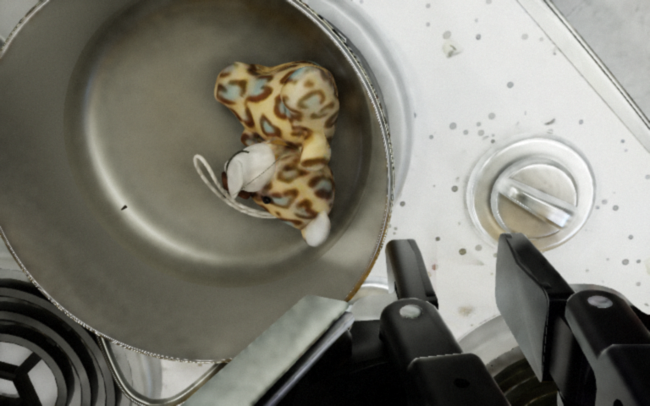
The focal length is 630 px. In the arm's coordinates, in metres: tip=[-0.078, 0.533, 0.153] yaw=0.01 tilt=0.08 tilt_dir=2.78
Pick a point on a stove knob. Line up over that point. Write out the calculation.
Stove knob: at (529, 201)
Going straight down, the gripper lands at: (421, 168)
Offset right in the picture ≈ 0.041 m
Offset up in the picture ≈ -0.009 m
Picture right, in the arm's axes = (cos(yaw), sin(yaw)) = (cos(0.01), sin(0.01)) = (1.000, 0.010)
Picture up, in the arm's axes = (-sin(yaw), cos(yaw)) = (-0.010, 1.000)
Move = offset right × picture right + offset up × picture up = 0.041 × (1.000, 0.010) + (-0.009) × (-0.010, 1.000) = (0.041, -0.009) m
New position = tip + move = (-0.078, 0.533) + (0.041, -0.009) = (-0.037, 0.524) m
Length of the move = √(0.041² + (-0.009)²) = 0.042 m
Lined up before the move (within 0.02 m)? 0.042 ≥ 0.02, so no
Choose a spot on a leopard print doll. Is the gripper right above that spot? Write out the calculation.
Leopard print doll: at (287, 178)
Going straight down, the gripper lands at: (421, 168)
Offset right in the picture ≈ -0.051 m
Offset up in the picture ≈ 0.013 m
Picture right, in the arm's axes = (cos(yaw), sin(yaw)) = (cos(0.01), sin(0.01)) = (1.000, 0.010)
Picture up, in the arm's axes = (-sin(yaw), cos(yaw)) = (-0.010, 1.000)
Move = offset right × picture right + offset up × picture up = -0.051 × (1.000, 0.010) + 0.013 × (-0.010, 1.000) = (-0.051, 0.012) m
New position = tip + move = (-0.078, 0.533) + (-0.051, 0.012) = (-0.129, 0.545) m
Length of the move = √((-0.051)² + 0.012²) = 0.052 m
Lined up (within 0.02 m)? 0.052 ≥ 0.02, so no
